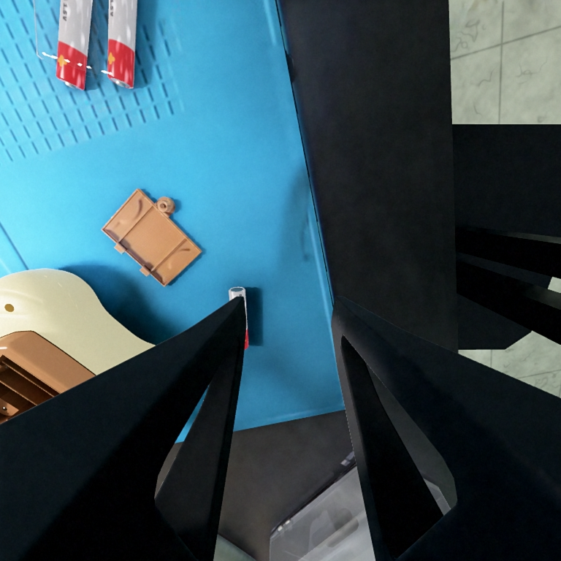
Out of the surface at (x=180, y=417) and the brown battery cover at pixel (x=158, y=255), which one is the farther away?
The brown battery cover at pixel (x=158, y=255).
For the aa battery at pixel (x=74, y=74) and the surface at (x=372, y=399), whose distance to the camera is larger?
The aa battery at pixel (x=74, y=74).
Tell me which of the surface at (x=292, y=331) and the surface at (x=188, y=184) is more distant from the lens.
The surface at (x=292, y=331).
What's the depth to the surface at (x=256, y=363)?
About 17.4 cm.
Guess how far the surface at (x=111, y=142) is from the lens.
About 12.8 cm.
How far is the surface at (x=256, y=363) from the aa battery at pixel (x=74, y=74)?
About 19.0 cm.
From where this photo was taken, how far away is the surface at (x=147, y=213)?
About 13.8 cm.
